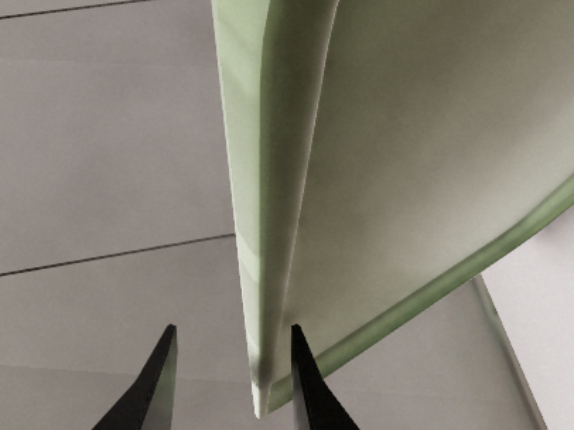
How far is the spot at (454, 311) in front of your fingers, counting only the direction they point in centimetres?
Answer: 27.1 centimetres
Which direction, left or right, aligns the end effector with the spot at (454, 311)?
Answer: right
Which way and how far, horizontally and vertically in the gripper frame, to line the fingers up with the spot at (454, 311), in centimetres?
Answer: 20.9 centimetres right and 17.7 centimetres down
